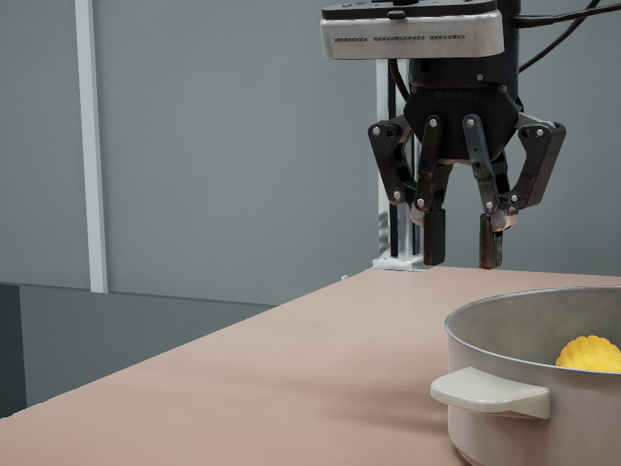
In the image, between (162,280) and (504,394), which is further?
(162,280)

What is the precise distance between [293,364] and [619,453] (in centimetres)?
39.0

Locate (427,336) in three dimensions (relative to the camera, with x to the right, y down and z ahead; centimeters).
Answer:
(10.7, 9.6, 109.4)

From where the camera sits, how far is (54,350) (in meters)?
2.401

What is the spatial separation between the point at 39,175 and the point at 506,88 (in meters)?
1.733

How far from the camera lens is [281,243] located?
7.050ft

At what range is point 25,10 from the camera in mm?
2334

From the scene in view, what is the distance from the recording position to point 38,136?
236.6 cm

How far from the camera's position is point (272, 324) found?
1.161 m

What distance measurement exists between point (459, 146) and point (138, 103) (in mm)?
1514

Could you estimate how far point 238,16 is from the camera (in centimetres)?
212.0

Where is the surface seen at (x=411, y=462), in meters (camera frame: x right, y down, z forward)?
(0.065, 0.148, 0.768)

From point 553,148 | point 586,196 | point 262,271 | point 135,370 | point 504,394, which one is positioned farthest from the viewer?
point 262,271

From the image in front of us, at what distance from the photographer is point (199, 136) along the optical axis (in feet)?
7.199

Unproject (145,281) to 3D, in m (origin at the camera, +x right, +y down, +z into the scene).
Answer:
(-0.318, 0.093, 2.299)

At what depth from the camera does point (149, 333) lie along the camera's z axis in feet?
7.501

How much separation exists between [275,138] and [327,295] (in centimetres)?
87.3

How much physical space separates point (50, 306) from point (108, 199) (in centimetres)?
26.1

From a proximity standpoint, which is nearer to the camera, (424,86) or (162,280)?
(424,86)

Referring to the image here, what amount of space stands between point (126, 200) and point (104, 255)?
0.124 meters

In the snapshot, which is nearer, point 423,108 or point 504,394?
point 504,394

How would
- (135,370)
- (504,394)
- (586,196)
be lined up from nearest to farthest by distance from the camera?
(504,394) < (135,370) < (586,196)

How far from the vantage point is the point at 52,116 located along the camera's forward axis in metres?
2.343
